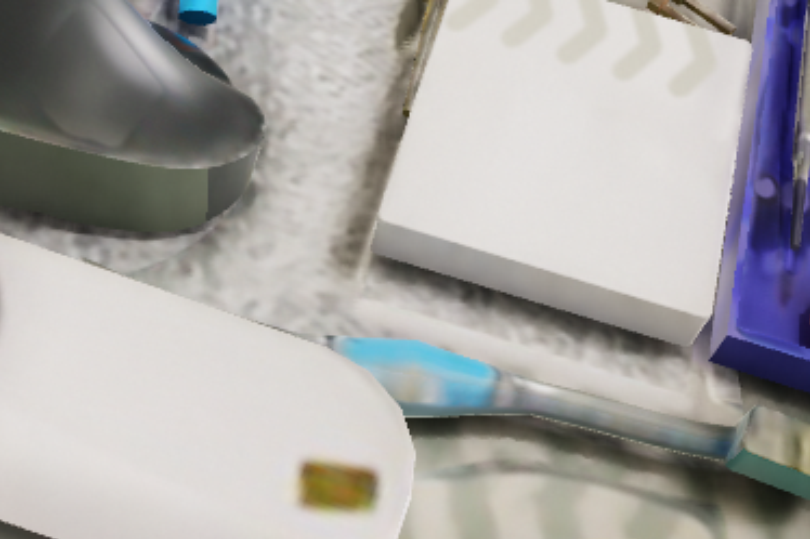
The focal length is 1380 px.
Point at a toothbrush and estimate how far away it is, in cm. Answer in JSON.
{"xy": [798, 442], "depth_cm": 24.0}
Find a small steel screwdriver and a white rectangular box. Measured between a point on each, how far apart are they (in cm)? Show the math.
Small steel screwdriver: at (802, 137), depth: about 28.5 cm
White rectangular box: at (642, 133), depth: about 27.6 cm
Difference across the image: about 3.6 cm
Depth difference = 28.5 - 27.6 = 0.9 cm
Total distance = sqrt(difference across the image^2 + depth difference^2) = sqrt(3.6^2 + 0.9^2) = 3.7 cm
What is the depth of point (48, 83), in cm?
25.2
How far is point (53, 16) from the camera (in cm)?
25.8
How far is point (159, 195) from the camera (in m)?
0.260
